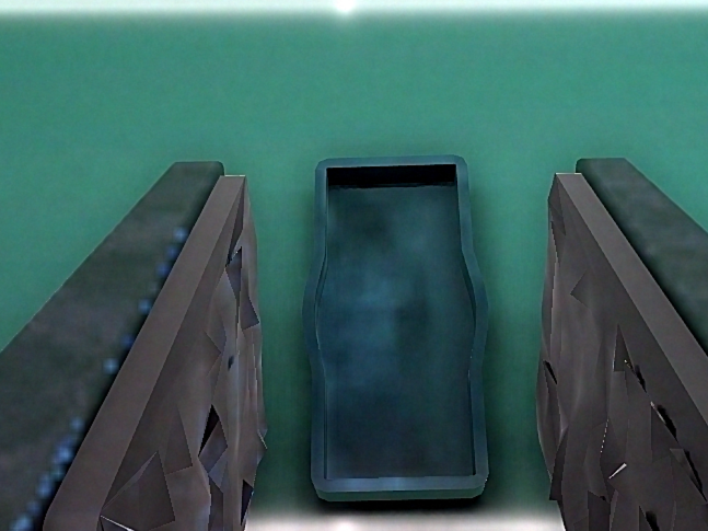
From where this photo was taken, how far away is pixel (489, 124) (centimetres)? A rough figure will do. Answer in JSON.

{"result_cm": 10}

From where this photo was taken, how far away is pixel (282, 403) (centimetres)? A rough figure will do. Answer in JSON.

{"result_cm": 9}

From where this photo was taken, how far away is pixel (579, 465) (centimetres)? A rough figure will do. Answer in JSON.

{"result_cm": 6}

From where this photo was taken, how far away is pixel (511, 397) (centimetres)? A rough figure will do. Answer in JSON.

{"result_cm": 9}

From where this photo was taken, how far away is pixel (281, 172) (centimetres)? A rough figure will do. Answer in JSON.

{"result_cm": 10}

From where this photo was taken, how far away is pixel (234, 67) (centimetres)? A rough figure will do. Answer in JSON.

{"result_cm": 11}

